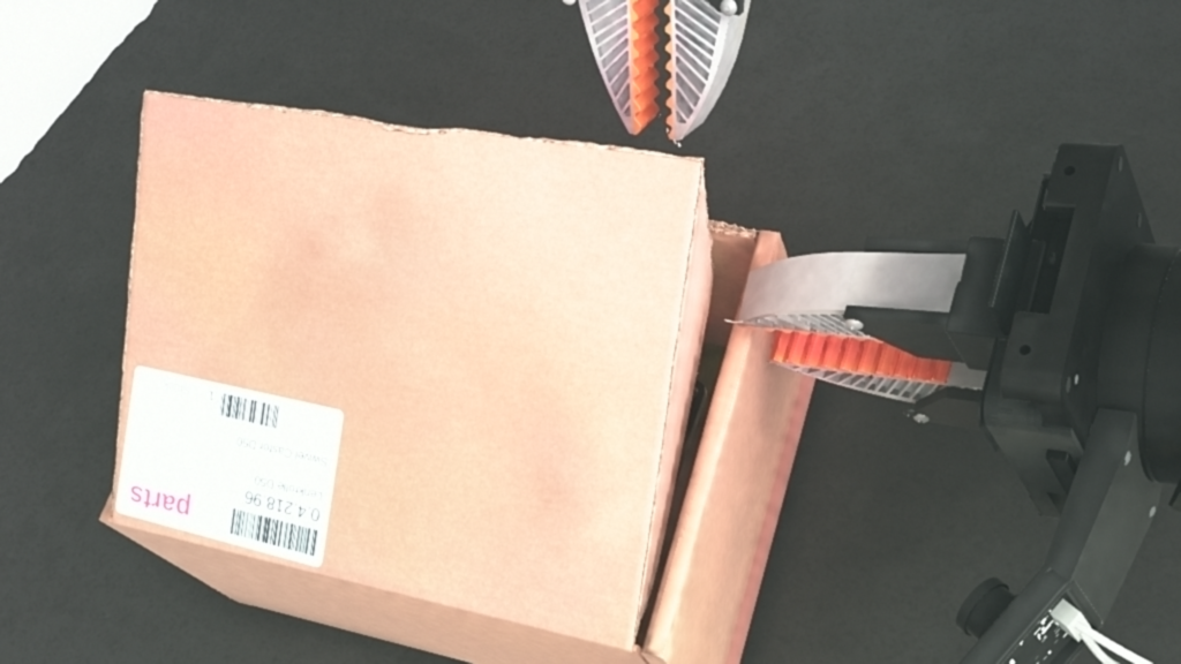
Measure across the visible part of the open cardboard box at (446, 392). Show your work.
Actual size: about 19.9 cm
Opposite edges: (123, 354), (800, 435)
Size in pixels = sqrt((800 - 123)^2 + (435 - 354)^2) = 682 px
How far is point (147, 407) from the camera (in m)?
0.435
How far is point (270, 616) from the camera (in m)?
0.515
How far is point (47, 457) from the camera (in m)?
0.569
